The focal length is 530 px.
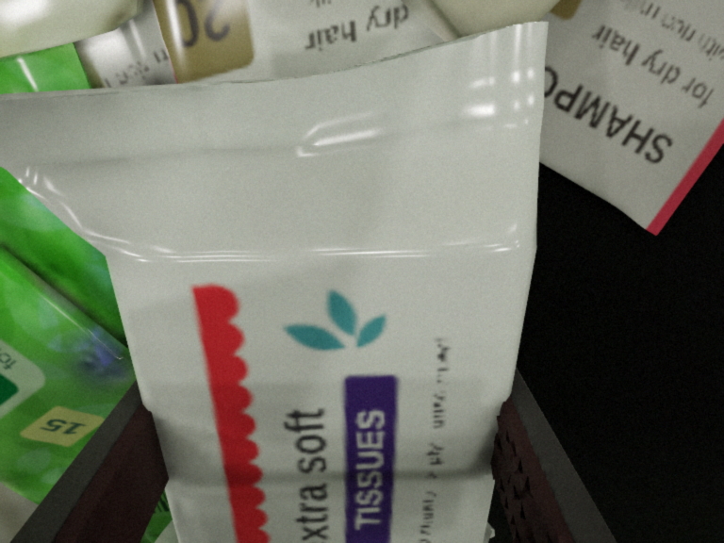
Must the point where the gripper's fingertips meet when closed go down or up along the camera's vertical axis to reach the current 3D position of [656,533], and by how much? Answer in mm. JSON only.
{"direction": "down", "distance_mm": 102}

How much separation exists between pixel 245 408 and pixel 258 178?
0.144 ft

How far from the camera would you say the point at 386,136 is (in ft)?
0.304

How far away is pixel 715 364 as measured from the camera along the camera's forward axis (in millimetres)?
205

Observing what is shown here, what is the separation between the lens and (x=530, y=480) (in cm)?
8.9

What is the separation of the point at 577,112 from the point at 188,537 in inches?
5.81

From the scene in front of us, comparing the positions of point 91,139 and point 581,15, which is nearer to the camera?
point 91,139

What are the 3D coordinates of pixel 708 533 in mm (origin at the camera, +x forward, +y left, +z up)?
(262, -172, -130)

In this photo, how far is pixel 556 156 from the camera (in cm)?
15.5

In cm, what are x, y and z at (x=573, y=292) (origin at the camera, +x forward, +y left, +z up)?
(18.7, -7.5, -0.7)

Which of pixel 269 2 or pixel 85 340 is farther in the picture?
pixel 85 340

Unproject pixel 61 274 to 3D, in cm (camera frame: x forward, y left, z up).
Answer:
(16.1, 9.1, -0.1)

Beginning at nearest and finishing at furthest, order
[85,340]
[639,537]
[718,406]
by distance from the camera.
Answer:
[85,340] → [718,406] → [639,537]

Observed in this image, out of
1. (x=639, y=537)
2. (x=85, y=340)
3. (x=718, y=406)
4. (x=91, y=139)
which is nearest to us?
(x=91, y=139)

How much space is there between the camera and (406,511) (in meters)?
0.119

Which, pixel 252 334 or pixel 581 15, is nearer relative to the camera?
pixel 252 334

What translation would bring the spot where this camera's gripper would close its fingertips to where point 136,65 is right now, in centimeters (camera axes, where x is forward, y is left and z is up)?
(0.8, 5.2, 8.0)

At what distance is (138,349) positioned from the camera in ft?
0.313

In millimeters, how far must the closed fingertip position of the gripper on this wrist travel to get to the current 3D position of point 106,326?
87

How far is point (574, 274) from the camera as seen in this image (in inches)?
7.22

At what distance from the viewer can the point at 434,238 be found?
0.287ft

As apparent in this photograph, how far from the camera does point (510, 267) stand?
89mm

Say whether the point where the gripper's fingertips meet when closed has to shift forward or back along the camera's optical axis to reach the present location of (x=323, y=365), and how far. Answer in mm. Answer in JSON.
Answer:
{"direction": "back", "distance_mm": 32}

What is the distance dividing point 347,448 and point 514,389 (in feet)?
0.119

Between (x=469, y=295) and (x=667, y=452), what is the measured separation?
0.642 feet

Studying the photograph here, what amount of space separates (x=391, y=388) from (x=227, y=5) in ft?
0.330
